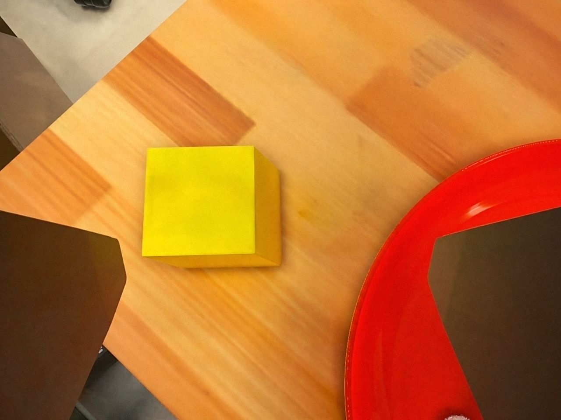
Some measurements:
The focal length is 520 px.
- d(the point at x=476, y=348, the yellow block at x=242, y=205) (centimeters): 10.8
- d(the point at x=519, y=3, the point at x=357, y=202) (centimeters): 12.3
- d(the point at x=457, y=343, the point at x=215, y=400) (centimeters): 11.7
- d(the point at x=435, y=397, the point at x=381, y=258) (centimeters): 5.4
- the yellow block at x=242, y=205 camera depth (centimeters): 18.2
